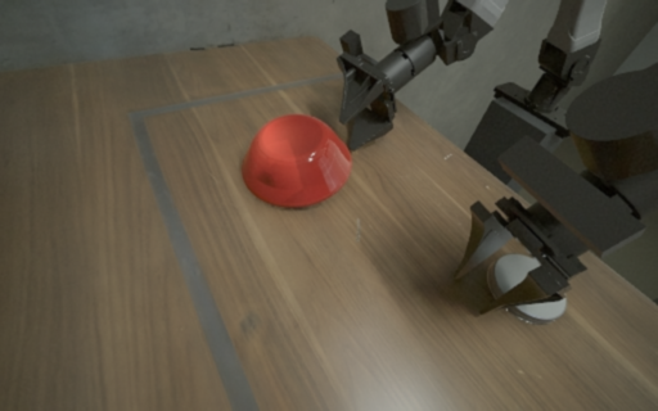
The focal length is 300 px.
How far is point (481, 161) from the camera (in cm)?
75.8
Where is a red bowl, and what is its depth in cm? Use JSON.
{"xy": [291, 153], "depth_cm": 38.2}
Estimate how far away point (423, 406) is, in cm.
27.1
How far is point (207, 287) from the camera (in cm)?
32.3
